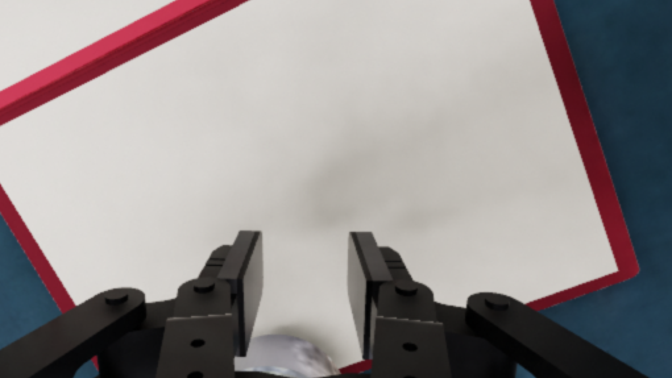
What's the distance from my viewpoint to point (x=78, y=312)? Use a full sentence. Answer: The range from the camera to point (x=78, y=312) is 9.9 cm.
what depth is point (x=303, y=128) at
Use a full sentence. Answer: Measured from the camera, point (x=303, y=128) is 18.3 cm away.
How far does point (x=78, y=312) sit from point (x=451, y=265)? Use a full sentence. Answer: As the crow flies, point (x=451, y=265) to point (x=78, y=312) is 14.1 cm.
When you look at this picture and think about how far things are from the camera, which would you say is nearer, point (x=46, y=156) or point (x=203, y=352)? Use a full sentence. Answer: Measured from the camera, the closer of point (x=46, y=156) and point (x=203, y=352) is point (x=203, y=352).
Judging by depth only, is point (x=630, y=322) nearer to the viewer than point (x=291, y=15)? Write 1 for yes and 0 for no. Answer: 0
Tell me the distance from the viewpoint to point (x=451, y=265). Use a full sentence. Answer: The camera sees point (x=451, y=265) at a depth of 19.9 cm.
